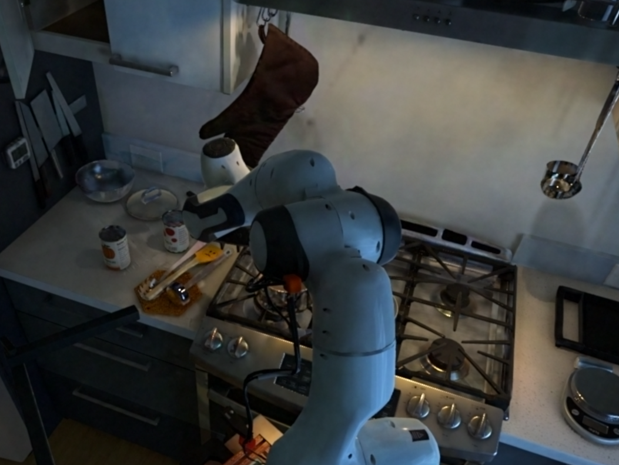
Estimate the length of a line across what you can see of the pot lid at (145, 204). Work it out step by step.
Actual span ≈ 17.5 cm
Edges: (126, 208), (178, 198)
Apparent span = √((178 - 126)² + (208 - 198)²) = 53 px
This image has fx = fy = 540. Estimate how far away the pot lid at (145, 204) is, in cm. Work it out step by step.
Depth = focal length · actual span / apparent span = 540 · 17.5 / 53 = 178.3 cm
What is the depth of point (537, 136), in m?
1.414
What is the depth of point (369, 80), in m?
1.476
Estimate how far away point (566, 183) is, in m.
1.209
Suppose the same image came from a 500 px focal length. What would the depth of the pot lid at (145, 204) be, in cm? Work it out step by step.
Depth = focal length · actual span / apparent span = 500 · 17.5 / 53 = 165.1 cm
